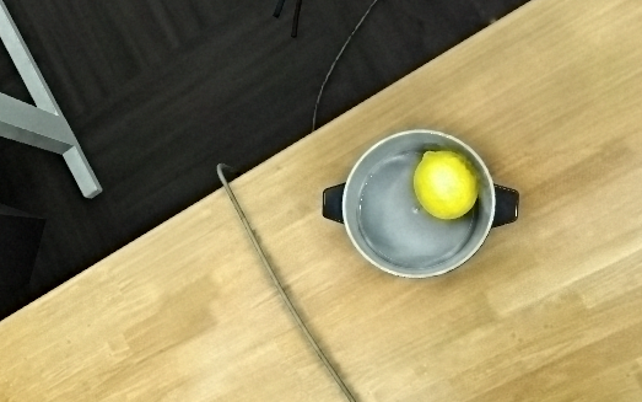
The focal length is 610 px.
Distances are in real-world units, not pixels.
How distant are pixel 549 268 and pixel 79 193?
120.2 centimetres

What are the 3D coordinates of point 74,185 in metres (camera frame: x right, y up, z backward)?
(-0.622, 0.040, -1.468)

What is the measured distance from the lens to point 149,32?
147.6 cm

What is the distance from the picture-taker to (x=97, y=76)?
1485 mm

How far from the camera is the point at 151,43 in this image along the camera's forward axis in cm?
147.2

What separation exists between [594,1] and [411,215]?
0.236 m

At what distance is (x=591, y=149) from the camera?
583mm

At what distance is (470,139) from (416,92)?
2.61 inches

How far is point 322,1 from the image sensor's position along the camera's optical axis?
4.671 feet

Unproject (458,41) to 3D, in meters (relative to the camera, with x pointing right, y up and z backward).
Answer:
(0.270, 0.321, -1.375)

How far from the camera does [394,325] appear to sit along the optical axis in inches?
23.17

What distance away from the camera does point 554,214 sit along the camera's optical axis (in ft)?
1.905

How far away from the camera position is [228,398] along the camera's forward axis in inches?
23.72

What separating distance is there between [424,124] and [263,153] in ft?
2.752

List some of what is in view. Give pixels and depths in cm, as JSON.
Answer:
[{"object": "yellow lemon", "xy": [458, 187], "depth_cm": 54.1}, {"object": "desk lamp cord", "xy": [284, 296], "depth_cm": 59.0}]
